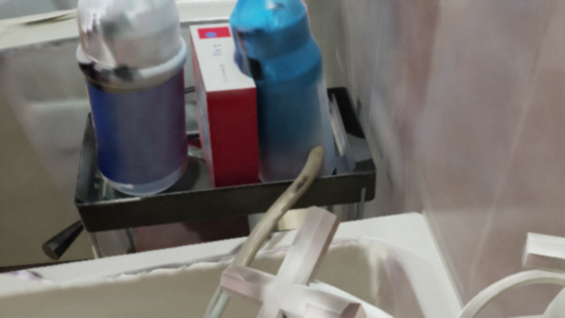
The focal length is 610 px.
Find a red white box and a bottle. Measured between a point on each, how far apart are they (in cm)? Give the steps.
Red white box: pixel (228, 108), depth ≈ 61.3 cm
Bottle: pixel (133, 88), depth ≈ 60.3 cm
Gap across the image ≈ 9.5 cm
Depth gap = 61.3 − 60.3 = 1.0 cm
Distance = √(gap across the image² + depth gap²) = √(9.5² + 1.0²) = 9.6 cm
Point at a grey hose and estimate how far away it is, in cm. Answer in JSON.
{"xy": [316, 160], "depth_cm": 64.8}
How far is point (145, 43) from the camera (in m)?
0.578
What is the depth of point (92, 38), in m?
0.574
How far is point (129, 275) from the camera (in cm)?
55.6
